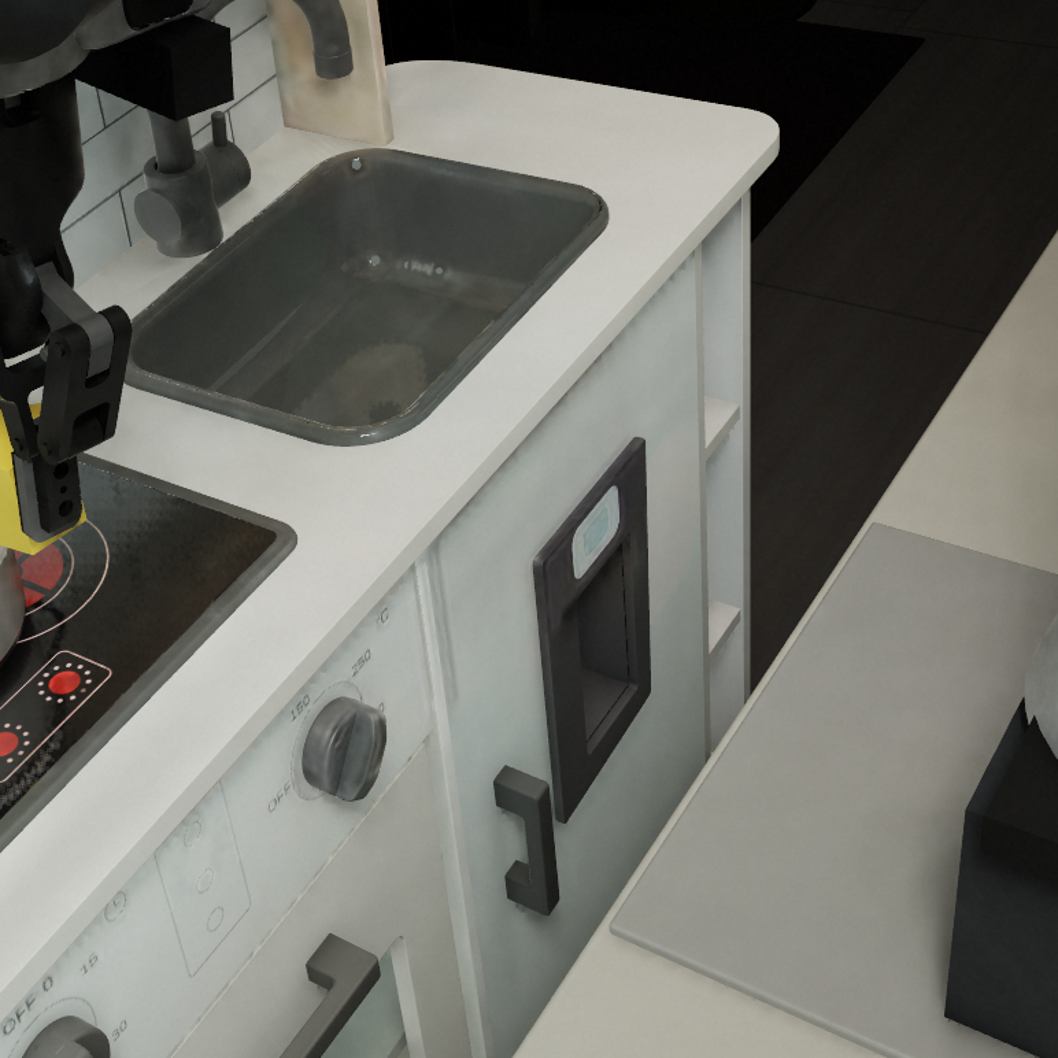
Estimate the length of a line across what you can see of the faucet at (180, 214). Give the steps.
True size ≈ 6.0 cm
Endpoints: (170, 257), (198, 149)
Apparent size = √((198 − 170)² + (257 − 149)²) = 112 px
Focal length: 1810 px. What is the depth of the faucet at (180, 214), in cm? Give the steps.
Depth = focal length × true size ÷ apparent size = 1810 × 6.0 ÷ 112 = 97.0 cm
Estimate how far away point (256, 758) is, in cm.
72.0
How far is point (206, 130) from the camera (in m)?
1.018
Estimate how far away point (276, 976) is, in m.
0.779
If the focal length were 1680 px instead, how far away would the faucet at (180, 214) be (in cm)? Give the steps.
Depth = focal length × true size ÷ apparent size = 1680 × 6.0 ÷ 112 = 90.0 cm
